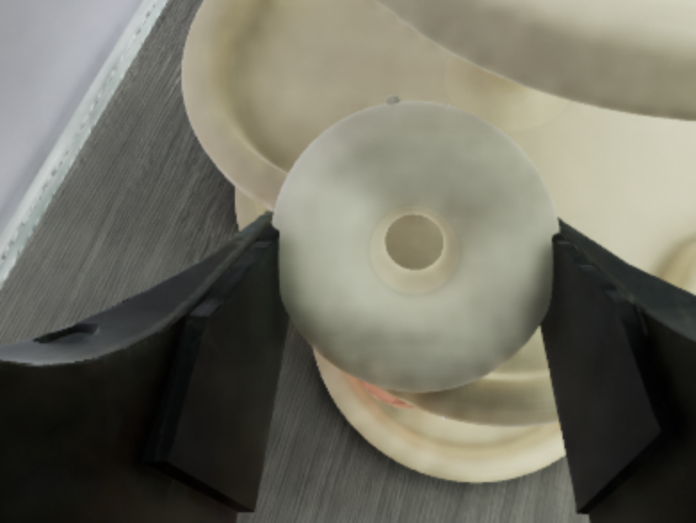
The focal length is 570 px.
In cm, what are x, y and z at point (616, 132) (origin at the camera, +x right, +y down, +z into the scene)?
(9.6, -4.6, 19.0)

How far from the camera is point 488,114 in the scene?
20.0 cm

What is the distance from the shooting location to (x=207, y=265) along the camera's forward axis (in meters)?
0.110

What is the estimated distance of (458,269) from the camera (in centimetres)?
12.7

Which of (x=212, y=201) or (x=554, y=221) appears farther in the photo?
(x=212, y=201)

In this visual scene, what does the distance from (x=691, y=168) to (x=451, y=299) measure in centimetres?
11.6

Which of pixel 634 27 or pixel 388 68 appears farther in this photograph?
pixel 388 68

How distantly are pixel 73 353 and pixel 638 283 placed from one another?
0.278 ft

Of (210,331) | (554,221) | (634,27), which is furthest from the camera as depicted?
(554,221)

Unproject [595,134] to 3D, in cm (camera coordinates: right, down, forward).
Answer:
(8.8, -4.6, 19.2)

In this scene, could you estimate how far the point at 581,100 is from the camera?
0.218 feet

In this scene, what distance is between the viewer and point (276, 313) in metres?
0.134

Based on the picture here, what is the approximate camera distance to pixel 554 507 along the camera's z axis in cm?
28.7

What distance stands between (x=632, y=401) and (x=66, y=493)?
0.074m

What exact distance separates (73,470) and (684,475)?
0.073 metres

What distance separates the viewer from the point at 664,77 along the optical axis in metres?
0.057

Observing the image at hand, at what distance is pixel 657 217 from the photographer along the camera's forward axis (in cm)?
17.9
